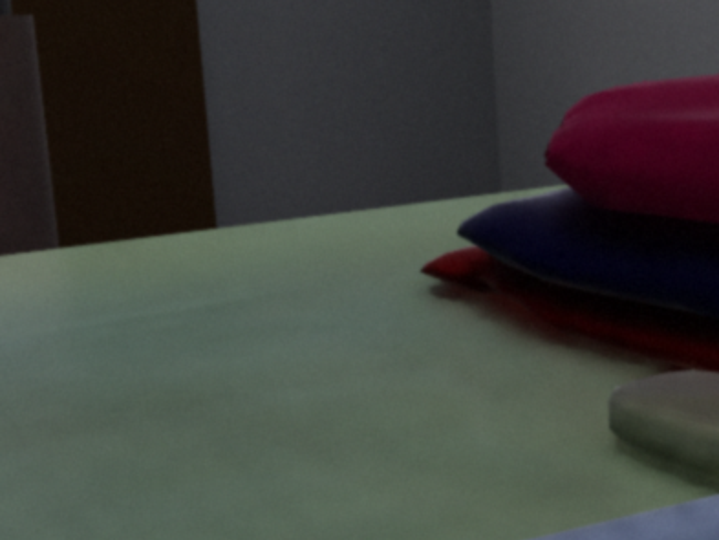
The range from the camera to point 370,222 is 601 mm.
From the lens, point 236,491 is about 258 mm away.
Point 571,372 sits 324 mm from the camera.
